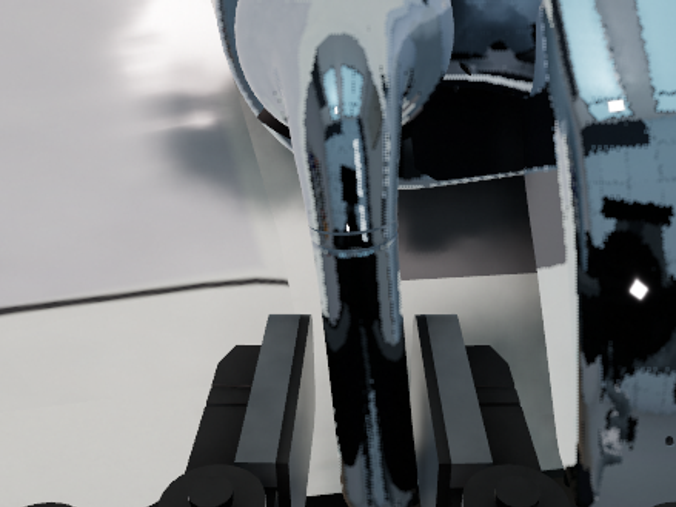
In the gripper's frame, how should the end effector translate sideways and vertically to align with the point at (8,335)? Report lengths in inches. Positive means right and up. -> (-3.3, -1.0)
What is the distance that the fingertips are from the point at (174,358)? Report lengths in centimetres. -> 7.7
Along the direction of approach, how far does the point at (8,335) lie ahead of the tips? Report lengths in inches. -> 2.1
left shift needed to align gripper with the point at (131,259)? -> Yes
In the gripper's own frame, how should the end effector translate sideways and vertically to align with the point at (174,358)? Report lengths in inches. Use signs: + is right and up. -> (-1.8, -1.3)
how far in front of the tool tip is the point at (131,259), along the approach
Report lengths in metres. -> 0.054
